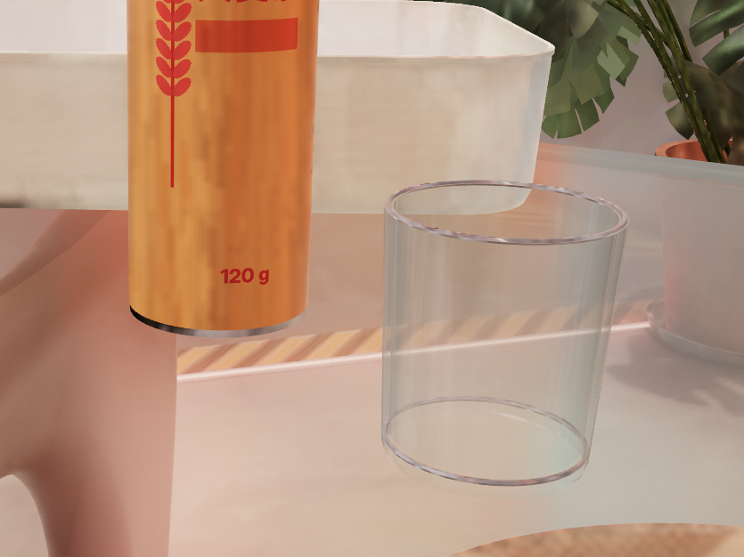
depth of the empty glass: 30.9 cm
the empty glass - width: 5.7 cm
